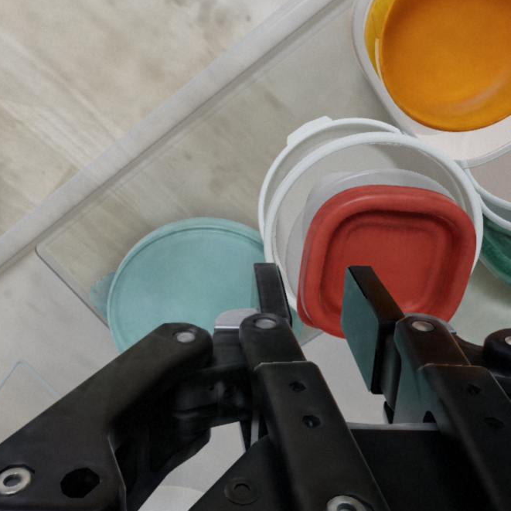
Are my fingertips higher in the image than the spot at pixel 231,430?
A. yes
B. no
A
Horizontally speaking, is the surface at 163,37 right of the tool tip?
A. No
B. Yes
A
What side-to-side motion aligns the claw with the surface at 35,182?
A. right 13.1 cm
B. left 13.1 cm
B
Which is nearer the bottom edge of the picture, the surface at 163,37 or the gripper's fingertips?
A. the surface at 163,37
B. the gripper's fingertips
B
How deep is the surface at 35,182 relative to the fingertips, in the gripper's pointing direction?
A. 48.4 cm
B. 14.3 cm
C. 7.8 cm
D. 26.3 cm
B
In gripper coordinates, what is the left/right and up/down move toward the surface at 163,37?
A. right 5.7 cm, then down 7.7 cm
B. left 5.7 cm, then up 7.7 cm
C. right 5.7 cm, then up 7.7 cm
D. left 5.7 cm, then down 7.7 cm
B
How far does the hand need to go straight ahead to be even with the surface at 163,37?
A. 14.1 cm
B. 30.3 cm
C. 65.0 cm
A
